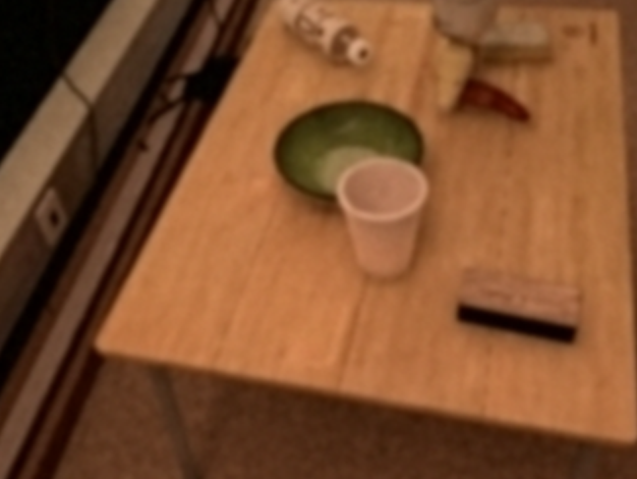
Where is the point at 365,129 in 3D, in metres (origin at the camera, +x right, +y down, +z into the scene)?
(0.068, -0.161, 1.101)

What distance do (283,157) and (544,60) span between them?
46.7 cm

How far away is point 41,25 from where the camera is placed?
4.468 ft

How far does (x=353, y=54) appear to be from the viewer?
1207mm

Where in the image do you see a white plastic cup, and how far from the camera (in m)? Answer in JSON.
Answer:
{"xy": [381, 229], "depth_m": 0.849}

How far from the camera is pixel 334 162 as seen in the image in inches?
42.39

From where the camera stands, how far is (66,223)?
1238 mm

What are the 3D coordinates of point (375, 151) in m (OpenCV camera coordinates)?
(0.081, -0.126, 1.084)

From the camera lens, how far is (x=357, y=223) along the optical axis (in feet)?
2.815

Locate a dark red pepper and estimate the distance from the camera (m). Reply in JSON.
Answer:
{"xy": [487, 94], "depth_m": 1.119}

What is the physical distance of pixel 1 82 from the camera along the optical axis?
1.253 m

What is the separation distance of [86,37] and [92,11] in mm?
102

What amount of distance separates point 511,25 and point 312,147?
1.361 ft

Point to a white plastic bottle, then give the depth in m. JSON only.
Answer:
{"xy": [336, 43], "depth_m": 1.219}

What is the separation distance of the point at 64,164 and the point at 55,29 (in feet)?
1.143

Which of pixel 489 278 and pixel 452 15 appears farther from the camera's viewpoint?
pixel 452 15

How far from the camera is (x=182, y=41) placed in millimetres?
2054

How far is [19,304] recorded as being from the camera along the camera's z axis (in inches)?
44.08
